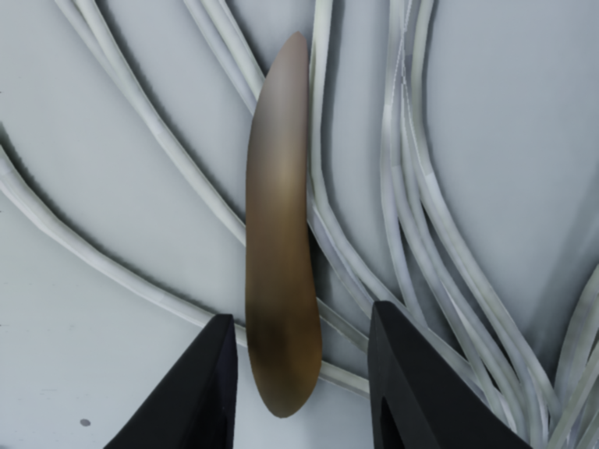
Measure the sideways offset of the surface at (260, 114) from the jaws. Report lengths in metres.
Answer:
left by 0.006 m
Is the surface at (217, 104) positioned to the left or right of the gripper in this frame?
[A] right
[B] left
Answer:
B
The distance from the gripper fingertips to the surface at (464, 125) is what?
[A] 0.075 m
[B] 0.026 m
[C] 0.044 m
Answer:
C
What is the projected distance from the fingertips to the surface at (260, 114) along the approach direction, in metres?
Answer:
0.008 m
